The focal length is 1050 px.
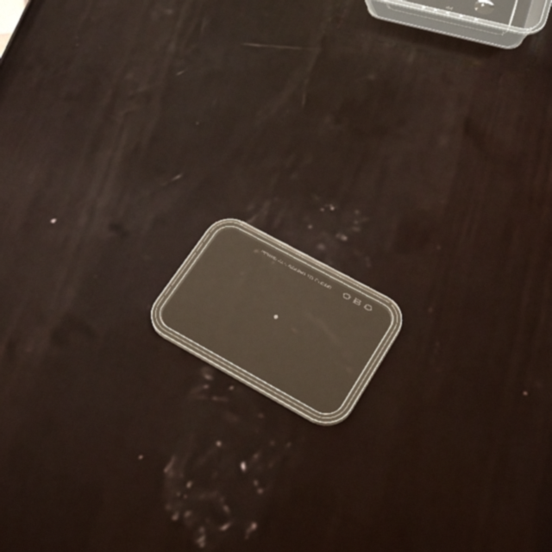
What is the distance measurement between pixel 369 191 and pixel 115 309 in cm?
22.9

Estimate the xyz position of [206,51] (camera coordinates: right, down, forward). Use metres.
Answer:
(-0.062, -0.201, 0.938)

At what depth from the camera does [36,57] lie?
37.01 inches

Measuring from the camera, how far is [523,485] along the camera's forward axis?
0.751 meters

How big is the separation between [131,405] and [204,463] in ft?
0.237

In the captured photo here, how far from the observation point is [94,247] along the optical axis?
2.788 feet

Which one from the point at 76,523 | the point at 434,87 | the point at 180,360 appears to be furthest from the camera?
the point at 434,87

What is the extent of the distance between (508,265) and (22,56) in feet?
1.527

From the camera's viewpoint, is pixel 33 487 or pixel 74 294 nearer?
pixel 33 487

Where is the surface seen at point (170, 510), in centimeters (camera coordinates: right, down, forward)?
(-7.6, 16.7, 75.0)

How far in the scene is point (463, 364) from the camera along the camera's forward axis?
2.606 feet

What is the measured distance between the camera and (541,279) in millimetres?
825

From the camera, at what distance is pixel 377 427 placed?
2.538 feet

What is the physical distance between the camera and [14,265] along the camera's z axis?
84.4cm

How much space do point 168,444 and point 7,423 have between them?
123mm

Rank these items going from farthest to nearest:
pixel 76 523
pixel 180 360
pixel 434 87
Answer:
pixel 434 87 → pixel 180 360 → pixel 76 523

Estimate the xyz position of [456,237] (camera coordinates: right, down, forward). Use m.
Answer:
(0.145, -0.031, 0.844)

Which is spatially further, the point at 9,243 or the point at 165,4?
the point at 165,4

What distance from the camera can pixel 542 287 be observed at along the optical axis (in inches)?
32.35

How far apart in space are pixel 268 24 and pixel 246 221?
0.676 ft

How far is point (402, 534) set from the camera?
29.03 inches

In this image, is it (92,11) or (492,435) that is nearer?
(492,435)

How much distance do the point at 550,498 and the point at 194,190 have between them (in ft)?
1.217
